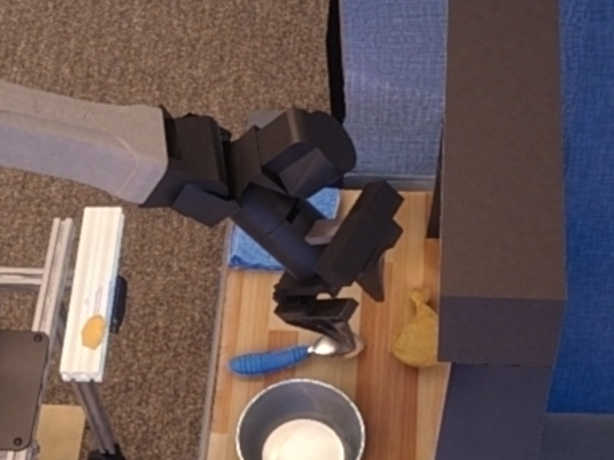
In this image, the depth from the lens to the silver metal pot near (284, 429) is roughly 1.36 m.
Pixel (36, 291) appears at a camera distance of 1.51 m.
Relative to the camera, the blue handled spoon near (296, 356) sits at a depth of 1.39 m.
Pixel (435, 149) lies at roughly 1.50 m from the camera.
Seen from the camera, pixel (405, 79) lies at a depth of 1.42 m.
